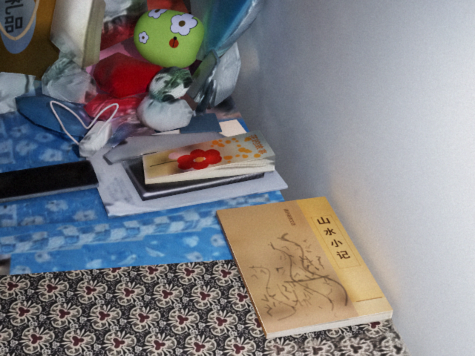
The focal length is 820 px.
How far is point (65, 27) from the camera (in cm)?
144.5
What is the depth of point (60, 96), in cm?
140.2
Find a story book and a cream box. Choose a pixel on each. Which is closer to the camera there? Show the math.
Story book: at (180, 164), depth ≈ 127.1 cm
Cream box: at (70, 37), depth ≈ 144.4 cm
Depths: 127.1 < 144.4
Closer to the camera: story book
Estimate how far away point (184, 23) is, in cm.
146.8
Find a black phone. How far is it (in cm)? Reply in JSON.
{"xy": [74, 173], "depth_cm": 126.4}
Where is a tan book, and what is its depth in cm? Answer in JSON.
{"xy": [319, 258], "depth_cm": 112.4}
